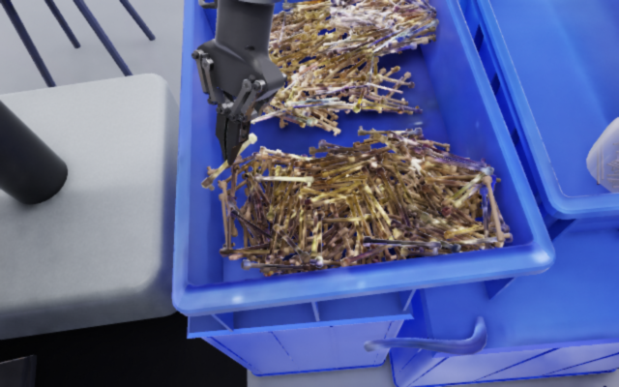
Q1. Is it the case that the tan rod at x=486, y=181 lies farther from the camera than the spot at pixel x=268, y=138?
A1. no

Q2. What's the camera depth reading for the mottled knobbed rod at x=319, y=218 in mm? Tell me briefly.
A2. 515 mm.

Q3. The spot at pixel x=116, y=96 is how far from the camera in mm? Tell me briefly.
A3. About 1116 mm.

Q4. Compared with the spot at pixel x=188, y=307, is the spot at pixel x=103, y=117 farther from the camera?
A4. yes

Q5. What's the length of the vector from the mottled knobbed rod at x=319, y=218 to the tan rod at x=486, y=181 in mm? Tell me briefly.
A5. About 206 mm.

Q6. The spot at pixel x=229, y=277 nearer to the lens than the spot at pixel x=448, y=276?
A6. no

Q7. Can you tell how far the spot at pixel x=509, y=123 is from the camera in mm? Tell me briefly.
A7. Roughly 635 mm from the viewpoint.

Q8. Work out how far the spot at pixel x=268, y=138 is from the spot at pixel x=448, y=276. Give it in mm. Tell me briefly.
A8. Somewhere around 382 mm.

